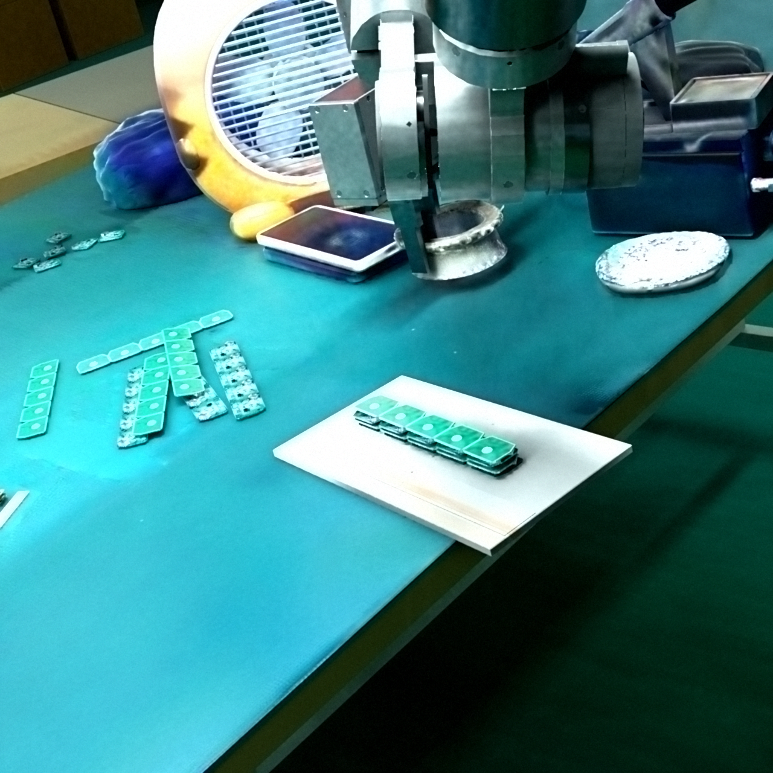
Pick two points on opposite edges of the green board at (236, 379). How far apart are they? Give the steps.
Physical size ≈ 2.5 cm
Endpoints: (222, 386), (250, 373)
Size in the image = √((250 − 222)² + (386 − 373)²) = 31 px
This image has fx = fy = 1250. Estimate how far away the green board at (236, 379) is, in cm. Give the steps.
Distance from the camera = focal length × physical size / size in the image = 1250 × 2.5 / 31 = 100.8 cm
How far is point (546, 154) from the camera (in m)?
0.676
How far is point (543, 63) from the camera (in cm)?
62.4
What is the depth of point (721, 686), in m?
1.629
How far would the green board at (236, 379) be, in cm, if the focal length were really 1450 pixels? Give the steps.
Distance from the camera = focal length × physical size / size in the image = 1450 × 2.5 / 31 = 116.9 cm
